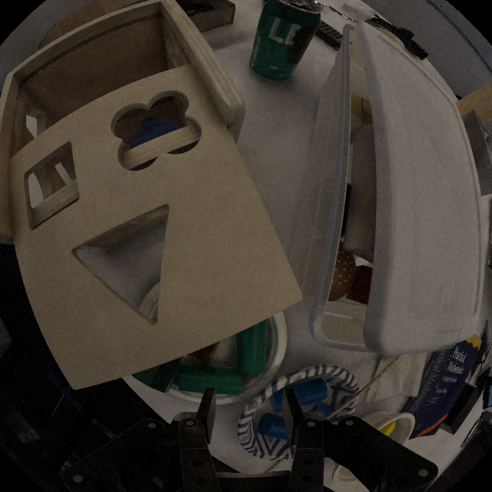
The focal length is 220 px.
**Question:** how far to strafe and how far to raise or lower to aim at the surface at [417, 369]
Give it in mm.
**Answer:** Right: 267 millimeters and down: 80 millimeters

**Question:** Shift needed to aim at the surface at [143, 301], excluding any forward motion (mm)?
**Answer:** Left: 98 millimeters and up: 57 millimeters

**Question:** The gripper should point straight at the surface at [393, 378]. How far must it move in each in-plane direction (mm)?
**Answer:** Right: 222 millimeters and down: 88 millimeters

